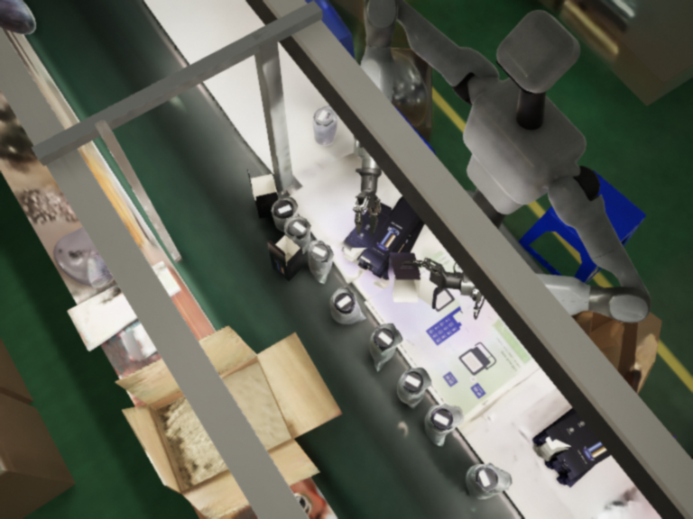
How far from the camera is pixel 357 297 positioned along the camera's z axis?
226.2 centimetres

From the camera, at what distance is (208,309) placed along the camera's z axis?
2.237 m

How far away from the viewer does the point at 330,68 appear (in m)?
1.682

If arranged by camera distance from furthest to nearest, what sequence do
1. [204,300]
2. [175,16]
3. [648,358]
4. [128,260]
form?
[175,16], [648,358], [204,300], [128,260]

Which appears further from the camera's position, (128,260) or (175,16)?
(175,16)

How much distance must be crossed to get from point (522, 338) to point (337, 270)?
0.882 metres

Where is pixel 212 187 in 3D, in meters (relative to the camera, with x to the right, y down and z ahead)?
(-0.476, -0.255, 2.406)

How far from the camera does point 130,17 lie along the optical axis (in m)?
2.684

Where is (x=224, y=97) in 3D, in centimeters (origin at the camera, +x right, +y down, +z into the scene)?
(-45.6, -60.4, 252.6)

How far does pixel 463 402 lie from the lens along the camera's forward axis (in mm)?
2116

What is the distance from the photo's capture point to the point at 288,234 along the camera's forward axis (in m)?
2.198

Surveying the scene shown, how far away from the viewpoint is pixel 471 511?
2016 millimetres

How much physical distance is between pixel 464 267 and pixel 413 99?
1819mm

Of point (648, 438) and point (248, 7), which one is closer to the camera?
point (648, 438)

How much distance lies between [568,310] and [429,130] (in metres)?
1.544

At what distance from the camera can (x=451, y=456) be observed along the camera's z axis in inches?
81.67

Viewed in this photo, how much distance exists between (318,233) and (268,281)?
0.239 meters

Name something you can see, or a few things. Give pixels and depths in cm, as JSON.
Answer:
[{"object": "bagged cylinder", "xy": [339, 312], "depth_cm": 211.6}, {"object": "open black carton", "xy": [291, 253], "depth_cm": 229.4}]
